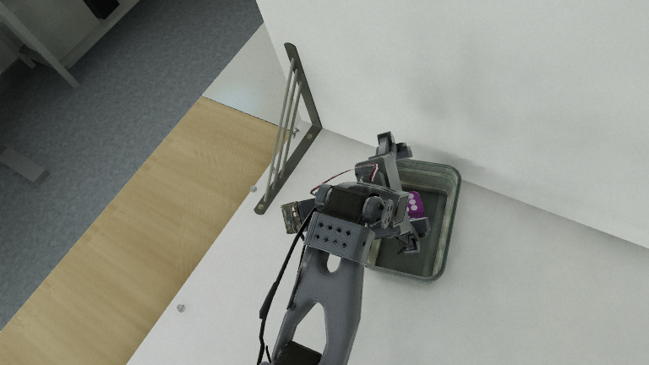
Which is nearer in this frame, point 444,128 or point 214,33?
point 444,128

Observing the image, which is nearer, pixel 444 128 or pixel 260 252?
pixel 444 128

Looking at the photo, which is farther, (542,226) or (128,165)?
(128,165)

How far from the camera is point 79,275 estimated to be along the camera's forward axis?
2.415ft

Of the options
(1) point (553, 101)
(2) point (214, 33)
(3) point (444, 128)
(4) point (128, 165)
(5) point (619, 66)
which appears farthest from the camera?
(2) point (214, 33)

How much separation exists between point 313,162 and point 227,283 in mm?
235

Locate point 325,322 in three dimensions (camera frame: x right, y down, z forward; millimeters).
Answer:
(1, 111, 352)

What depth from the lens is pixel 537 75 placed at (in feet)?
1.432

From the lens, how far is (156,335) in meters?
0.637

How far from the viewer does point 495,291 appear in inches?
22.67

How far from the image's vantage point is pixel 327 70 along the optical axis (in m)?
0.621

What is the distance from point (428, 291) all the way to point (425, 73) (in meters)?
0.283

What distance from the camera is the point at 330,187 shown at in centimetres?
38.0

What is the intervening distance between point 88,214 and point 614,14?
72.62 inches

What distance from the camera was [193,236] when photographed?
0.731m

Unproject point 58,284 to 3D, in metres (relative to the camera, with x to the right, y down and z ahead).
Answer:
(-0.441, 0.169, 0.736)

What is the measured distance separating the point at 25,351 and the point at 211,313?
31.2 centimetres

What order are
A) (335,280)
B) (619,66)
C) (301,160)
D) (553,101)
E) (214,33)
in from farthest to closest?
1. (214,33)
2. (301,160)
3. (553,101)
4. (619,66)
5. (335,280)

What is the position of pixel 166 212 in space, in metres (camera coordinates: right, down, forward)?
(-0.274, 0.052, 0.767)

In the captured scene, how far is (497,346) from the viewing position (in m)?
0.543

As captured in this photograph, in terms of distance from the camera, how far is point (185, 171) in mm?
805

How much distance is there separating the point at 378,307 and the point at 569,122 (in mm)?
323

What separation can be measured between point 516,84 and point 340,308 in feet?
0.971
